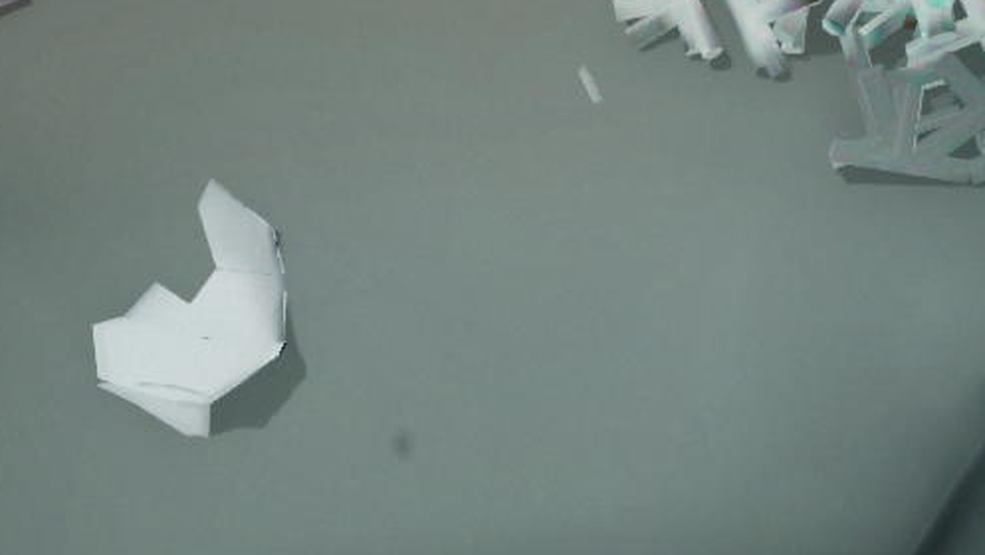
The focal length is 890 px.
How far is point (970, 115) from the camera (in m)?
0.119
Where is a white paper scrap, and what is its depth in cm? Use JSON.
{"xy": [147, 339], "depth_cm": 15.0}
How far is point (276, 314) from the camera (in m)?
0.148
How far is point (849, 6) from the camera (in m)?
0.120
